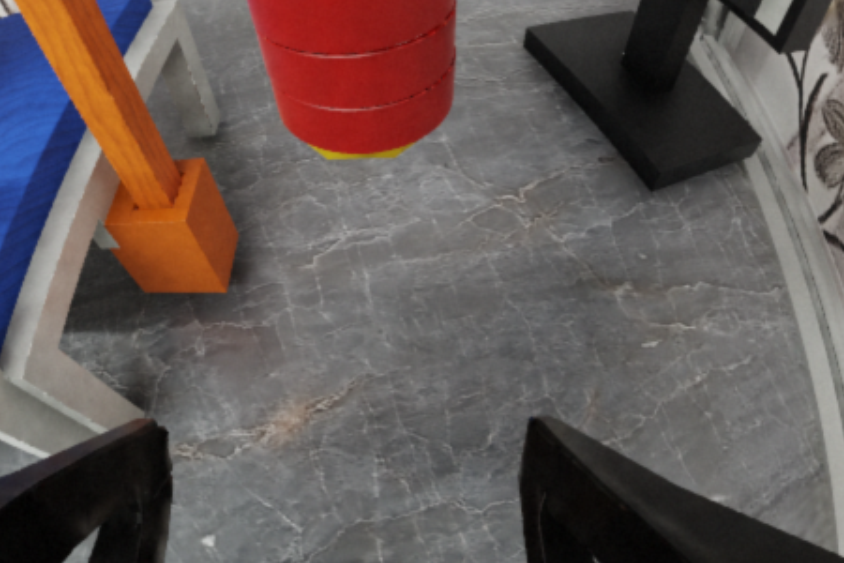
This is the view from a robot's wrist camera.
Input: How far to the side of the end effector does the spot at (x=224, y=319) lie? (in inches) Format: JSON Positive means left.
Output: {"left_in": 2.4}
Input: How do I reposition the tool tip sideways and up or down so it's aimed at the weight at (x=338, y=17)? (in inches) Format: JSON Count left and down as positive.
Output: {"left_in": 0.0, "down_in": -2.7}
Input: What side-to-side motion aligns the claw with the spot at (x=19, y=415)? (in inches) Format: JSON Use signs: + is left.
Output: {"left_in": 4.2}
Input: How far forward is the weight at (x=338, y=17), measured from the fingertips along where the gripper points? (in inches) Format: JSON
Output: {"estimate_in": 1.3}
